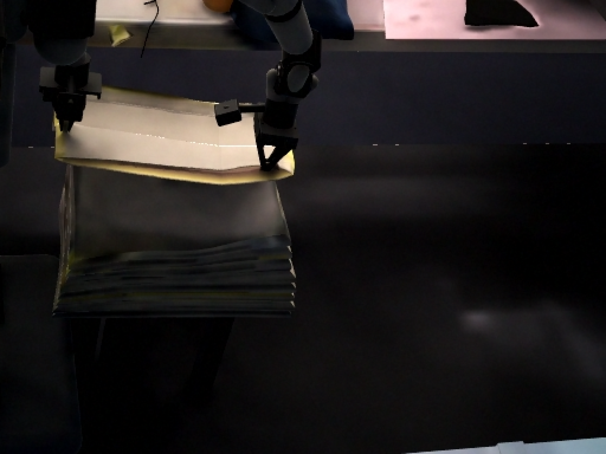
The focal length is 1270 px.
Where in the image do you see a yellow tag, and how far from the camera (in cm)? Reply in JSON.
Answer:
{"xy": [115, 37], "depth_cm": 239.7}

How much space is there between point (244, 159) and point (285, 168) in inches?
3.12

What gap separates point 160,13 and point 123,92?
0.168m

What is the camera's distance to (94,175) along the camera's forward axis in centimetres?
229.5

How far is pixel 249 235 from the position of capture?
227.5 centimetres

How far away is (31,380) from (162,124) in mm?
584

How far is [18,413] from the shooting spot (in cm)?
247.6

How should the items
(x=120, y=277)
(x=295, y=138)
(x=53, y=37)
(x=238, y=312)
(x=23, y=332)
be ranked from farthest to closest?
(x=23, y=332), (x=238, y=312), (x=120, y=277), (x=295, y=138), (x=53, y=37)

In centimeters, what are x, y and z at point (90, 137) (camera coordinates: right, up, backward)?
(-37.0, 15.6, -221.6)

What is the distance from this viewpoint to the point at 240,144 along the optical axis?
7.800 feet

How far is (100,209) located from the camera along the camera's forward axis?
2.241 metres

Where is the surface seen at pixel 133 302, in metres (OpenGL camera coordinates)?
(-0.314, -0.139, -2.349)

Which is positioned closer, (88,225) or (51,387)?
(88,225)

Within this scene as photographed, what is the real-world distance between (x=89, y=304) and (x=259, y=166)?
1.353 feet

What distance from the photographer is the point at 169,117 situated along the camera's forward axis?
2.407m

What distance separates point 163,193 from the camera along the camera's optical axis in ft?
7.529

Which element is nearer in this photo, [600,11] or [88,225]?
[88,225]

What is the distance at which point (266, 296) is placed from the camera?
2.397 metres
